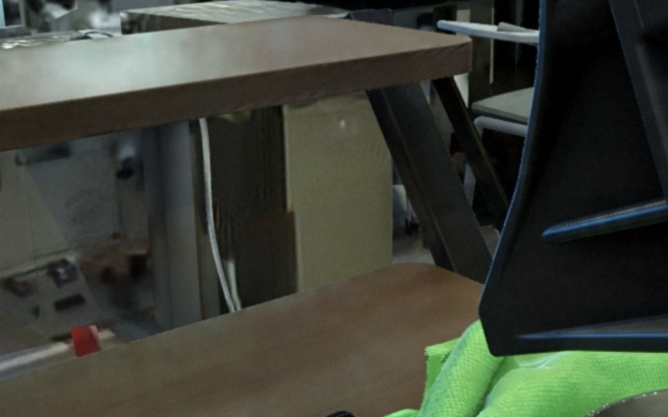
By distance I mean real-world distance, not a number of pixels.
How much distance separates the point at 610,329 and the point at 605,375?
0.240 m

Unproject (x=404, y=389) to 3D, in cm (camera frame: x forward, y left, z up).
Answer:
(46.6, -3.0, -7.8)

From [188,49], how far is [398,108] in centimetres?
14.0

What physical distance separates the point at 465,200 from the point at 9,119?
0.954 feet

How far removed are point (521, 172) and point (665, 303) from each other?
40 millimetres

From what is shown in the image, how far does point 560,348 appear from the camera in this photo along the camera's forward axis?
22.4 centimetres

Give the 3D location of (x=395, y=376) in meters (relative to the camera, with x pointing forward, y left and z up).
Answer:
(0.477, -0.027, -0.074)

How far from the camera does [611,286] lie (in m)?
0.212

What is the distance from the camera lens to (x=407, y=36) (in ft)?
1.837

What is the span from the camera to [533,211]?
0.739ft

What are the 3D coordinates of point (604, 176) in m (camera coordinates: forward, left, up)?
(0.208, -0.052, 0.006)

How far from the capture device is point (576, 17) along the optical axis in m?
0.191

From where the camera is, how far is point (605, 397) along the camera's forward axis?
1.405 feet

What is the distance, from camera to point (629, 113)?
0.656ft

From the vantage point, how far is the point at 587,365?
434mm

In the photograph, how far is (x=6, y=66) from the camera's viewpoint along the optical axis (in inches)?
19.62
